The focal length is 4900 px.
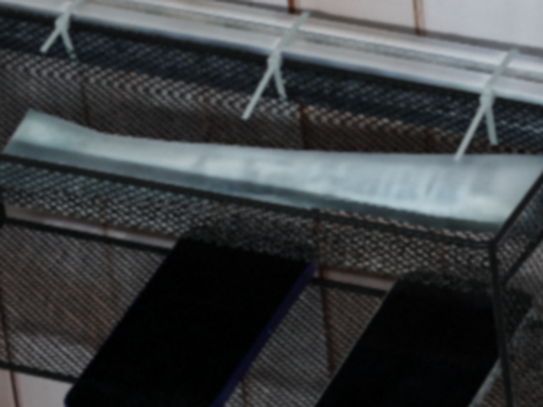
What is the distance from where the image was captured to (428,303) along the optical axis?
7.586 feet

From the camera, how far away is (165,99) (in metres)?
2.326

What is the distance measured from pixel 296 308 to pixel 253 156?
11.2cm

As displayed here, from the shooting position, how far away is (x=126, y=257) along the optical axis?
7.841 ft

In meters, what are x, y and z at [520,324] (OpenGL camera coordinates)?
(0.116, -0.057, -2.292)

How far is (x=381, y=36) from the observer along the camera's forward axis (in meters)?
2.289

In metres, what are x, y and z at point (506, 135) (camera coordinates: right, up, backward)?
(0.108, 0.031, -2.258)

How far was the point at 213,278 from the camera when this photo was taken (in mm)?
2346

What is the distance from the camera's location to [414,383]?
2.267 metres

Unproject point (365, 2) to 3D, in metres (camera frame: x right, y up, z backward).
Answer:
(0.044, 0.095, -2.312)

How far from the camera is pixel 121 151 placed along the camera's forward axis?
7.459 ft

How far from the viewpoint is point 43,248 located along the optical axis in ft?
7.882

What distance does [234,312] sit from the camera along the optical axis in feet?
7.624
